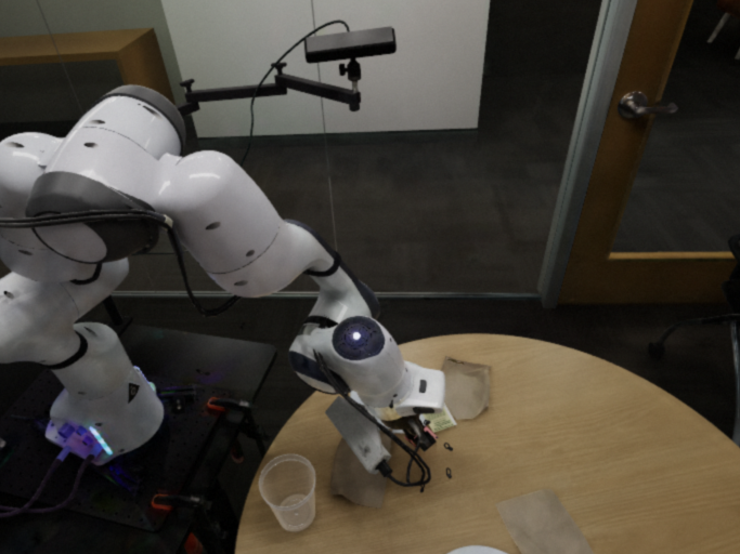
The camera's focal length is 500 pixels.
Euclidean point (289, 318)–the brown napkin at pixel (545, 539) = 164.9 centimeters
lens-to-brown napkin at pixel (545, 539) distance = 82.2 centimeters
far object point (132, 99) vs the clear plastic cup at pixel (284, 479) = The clear plastic cup at pixel (284, 479)
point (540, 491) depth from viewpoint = 88.3 centimeters
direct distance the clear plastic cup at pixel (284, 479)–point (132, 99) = 64.3 centimeters
